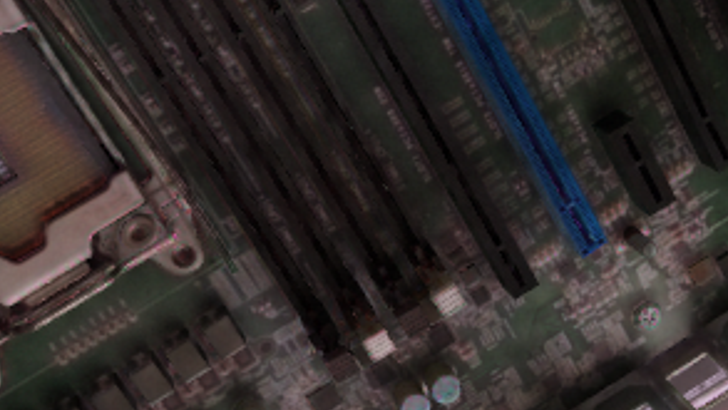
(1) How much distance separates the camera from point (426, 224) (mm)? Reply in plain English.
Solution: From where the picture was taken, point (426, 224) is about 325 millimetres away.
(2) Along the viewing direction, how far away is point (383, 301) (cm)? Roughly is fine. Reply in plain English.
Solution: The range from the camera to point (383, 301) is 33 centimetres.
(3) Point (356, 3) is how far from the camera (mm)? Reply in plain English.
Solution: In this image, the depth of point (356, 3) is roughly 295 millimetres.
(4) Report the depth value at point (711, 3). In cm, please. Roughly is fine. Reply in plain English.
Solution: Relative to the camera, point (711, 3) sits at a depth of 32 centimetres.
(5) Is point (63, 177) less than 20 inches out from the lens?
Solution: yes
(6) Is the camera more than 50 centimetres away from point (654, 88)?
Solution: no
